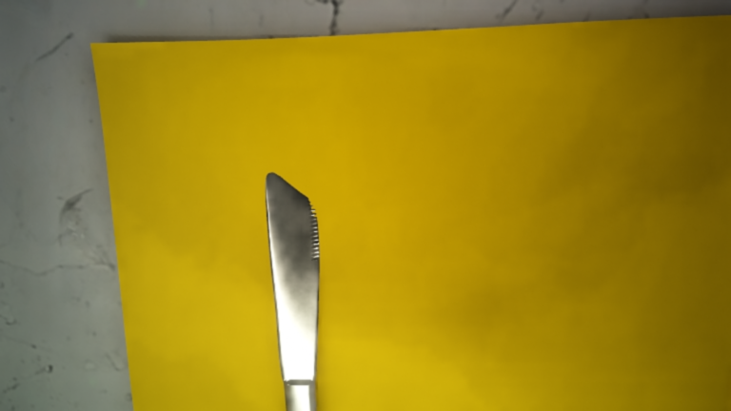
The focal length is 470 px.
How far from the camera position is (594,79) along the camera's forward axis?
129 mm

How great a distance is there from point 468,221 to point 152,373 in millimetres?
111

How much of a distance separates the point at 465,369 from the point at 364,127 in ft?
0.263

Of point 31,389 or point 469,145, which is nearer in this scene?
point 469,145

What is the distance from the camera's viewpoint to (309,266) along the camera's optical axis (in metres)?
0.142

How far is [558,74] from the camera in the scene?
129 mm

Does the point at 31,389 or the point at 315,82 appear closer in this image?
the point at 315,82

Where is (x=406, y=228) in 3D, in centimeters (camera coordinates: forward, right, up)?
(13.9, 1.2, -0.7)

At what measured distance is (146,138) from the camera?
0.138 metres

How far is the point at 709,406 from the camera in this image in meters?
0.143

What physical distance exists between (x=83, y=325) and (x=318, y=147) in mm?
97

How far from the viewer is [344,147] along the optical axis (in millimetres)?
136

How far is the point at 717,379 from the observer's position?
14.1 centimetres

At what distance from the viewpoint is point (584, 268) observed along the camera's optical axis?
0.453 ft

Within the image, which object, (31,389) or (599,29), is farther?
(31,389)

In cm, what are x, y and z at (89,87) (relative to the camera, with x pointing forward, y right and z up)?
(14.0, -8.2, 3.5)

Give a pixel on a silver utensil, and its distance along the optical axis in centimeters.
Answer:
(295, 262), 14.2 centimeters

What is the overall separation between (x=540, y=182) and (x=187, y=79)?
0.105 meters
